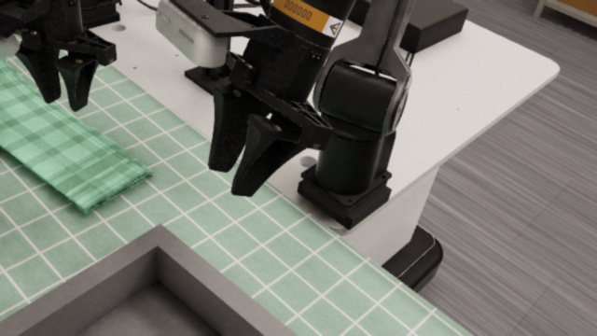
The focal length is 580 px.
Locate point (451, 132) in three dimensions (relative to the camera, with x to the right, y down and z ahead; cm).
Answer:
(24.2, -5.7, 92.8)

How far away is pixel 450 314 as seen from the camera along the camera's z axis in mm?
1592

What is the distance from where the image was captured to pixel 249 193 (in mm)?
490

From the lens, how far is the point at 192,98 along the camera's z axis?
35.26 inches

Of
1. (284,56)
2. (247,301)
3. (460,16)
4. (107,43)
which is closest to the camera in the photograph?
(284,56)

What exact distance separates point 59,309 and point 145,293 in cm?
10.3

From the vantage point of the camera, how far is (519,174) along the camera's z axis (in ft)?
6.976

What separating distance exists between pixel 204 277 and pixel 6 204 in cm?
27.6

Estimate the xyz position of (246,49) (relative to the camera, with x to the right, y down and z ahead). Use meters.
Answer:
(-0.041, -0.093, 0.458)

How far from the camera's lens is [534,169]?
216.3 cm

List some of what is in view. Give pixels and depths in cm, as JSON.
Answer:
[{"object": "hand towel", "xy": [33, 125], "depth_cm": 76.4}]

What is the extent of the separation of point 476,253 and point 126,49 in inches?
49.02

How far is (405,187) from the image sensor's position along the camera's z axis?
810mm

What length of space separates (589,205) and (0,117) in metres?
1.909

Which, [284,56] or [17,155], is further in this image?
[17,155]

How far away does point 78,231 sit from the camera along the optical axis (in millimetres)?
660

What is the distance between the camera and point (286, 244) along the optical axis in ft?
2.266

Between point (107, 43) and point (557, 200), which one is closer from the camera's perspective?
point (107, 43)
